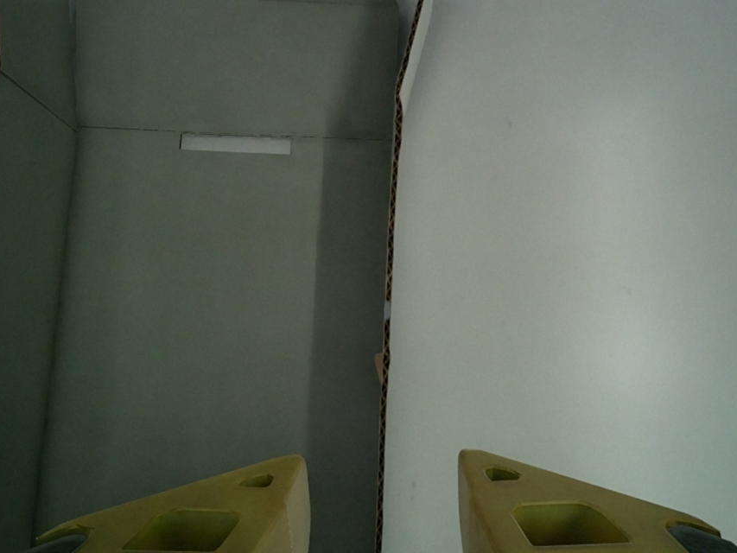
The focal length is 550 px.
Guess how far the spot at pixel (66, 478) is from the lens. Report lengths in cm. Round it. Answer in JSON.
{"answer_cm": 16}
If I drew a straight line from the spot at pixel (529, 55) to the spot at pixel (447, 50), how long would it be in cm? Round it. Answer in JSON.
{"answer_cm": 3}
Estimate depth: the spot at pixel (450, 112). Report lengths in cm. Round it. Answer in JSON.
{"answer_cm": 18}
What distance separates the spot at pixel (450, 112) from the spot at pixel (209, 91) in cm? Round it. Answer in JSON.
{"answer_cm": 8}
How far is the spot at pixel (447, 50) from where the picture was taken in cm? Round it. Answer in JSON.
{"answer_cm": 18}
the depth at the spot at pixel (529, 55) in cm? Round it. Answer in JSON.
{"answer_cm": 18}
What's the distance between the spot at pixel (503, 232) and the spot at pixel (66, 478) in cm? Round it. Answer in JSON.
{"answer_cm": 15}
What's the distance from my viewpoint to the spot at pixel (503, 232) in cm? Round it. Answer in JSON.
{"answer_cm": 17}
